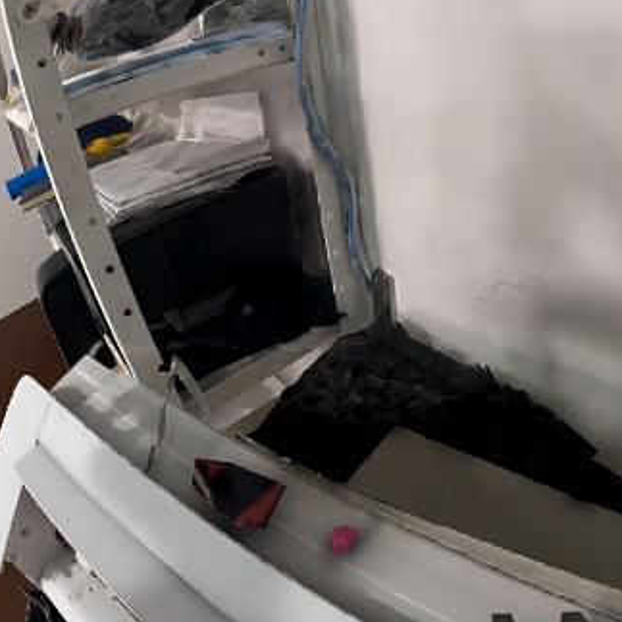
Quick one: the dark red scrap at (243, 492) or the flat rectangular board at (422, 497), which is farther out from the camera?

the flat rectangular board

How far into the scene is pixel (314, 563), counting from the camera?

24.4cm

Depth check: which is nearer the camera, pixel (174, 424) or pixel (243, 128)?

pixel (174, 424)

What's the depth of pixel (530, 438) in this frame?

45.9cm

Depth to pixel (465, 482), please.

43.8cm

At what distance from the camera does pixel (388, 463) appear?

47.5cm

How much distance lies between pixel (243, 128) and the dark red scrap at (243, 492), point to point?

60.7cm

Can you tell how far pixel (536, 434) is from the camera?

46.3cm

